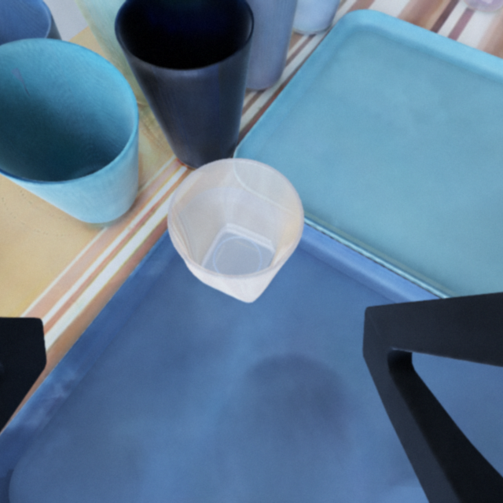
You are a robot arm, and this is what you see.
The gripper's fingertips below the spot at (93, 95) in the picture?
Yes

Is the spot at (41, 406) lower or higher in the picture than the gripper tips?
Lower

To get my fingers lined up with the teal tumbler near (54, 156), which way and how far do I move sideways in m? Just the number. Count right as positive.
-0.126

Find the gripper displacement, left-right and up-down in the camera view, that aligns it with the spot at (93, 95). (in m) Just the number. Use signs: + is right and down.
[-0.082, -0.103]

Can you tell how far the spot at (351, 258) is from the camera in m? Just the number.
0.222

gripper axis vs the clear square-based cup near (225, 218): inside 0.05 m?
Yes

